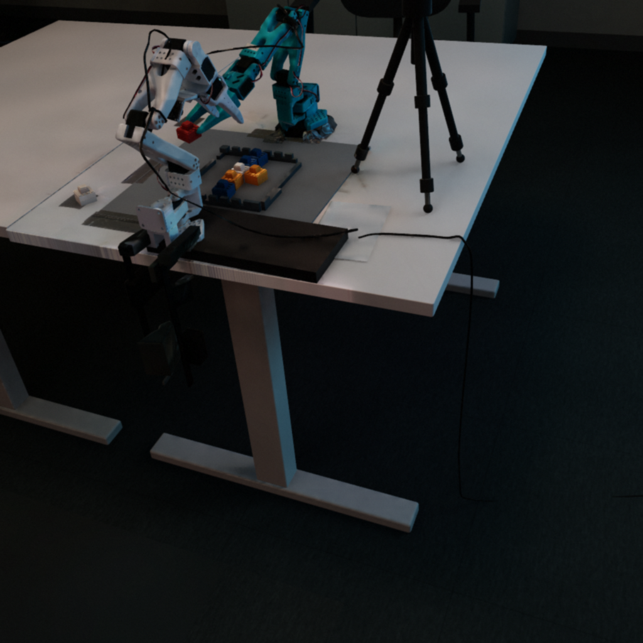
Distance from camera to pixel (546, 273): does it exceed 3.9 feet?

yes

In this photo, does pixel (109, 630) lie less than 2.5 feet from the point the shot was taken from?

no

please estimate depth for pixel (281, 566)
Report lengths in feet. Round it. Tell me briefly.

Looks like 5 feet.

How much farther from the camera is pixel (87, 73) than pixel (399, 498)? Report lengths in feet. Round it. Tell me briefly.

That's about 1 foot.

